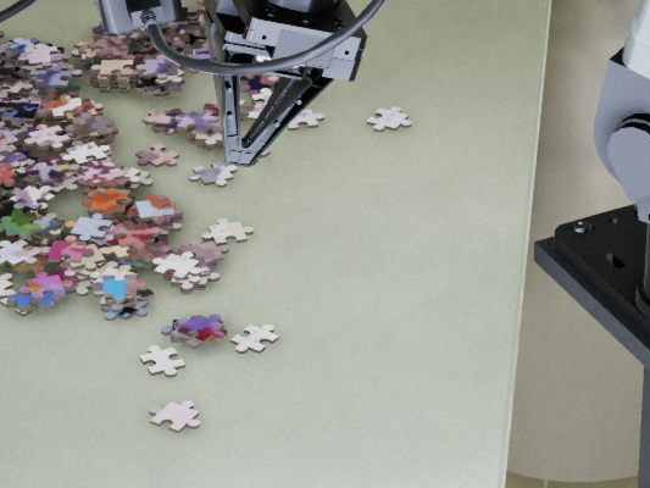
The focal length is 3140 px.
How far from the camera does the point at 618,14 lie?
2.47 meters

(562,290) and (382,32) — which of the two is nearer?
(382,32)

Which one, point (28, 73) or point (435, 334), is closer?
point (435, 334)

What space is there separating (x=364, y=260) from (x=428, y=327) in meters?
0.07

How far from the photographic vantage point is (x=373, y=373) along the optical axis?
157.9cm

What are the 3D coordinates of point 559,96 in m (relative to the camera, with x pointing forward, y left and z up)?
(2.510, -0.187, 0.117)

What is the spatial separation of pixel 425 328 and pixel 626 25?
906 millimetres

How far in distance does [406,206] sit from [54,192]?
0.19 metres

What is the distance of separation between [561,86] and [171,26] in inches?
27.22

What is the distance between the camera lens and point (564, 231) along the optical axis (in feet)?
5.48

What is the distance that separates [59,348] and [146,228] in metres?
0.10

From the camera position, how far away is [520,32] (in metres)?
1.89

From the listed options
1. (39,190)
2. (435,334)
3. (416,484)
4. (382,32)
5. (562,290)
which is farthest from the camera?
(562,290)

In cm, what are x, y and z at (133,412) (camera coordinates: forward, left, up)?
(155.2, 9.4, -8.3)

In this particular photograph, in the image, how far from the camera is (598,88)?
250.1cm

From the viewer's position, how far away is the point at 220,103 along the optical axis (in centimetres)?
165.3

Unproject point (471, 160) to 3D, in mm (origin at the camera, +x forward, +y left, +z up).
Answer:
(1758, -82, 47)

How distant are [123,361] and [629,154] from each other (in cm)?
27.7

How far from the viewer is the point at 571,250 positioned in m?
1.66

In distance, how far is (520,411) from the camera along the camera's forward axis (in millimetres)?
2681

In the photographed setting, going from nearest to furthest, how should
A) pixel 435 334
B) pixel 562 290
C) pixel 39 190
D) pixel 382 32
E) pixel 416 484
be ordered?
pixel 416 484
pixel 435 334
pixel 39 190
pixel 382 32
pixel 562 290

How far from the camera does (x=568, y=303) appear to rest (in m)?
2.61
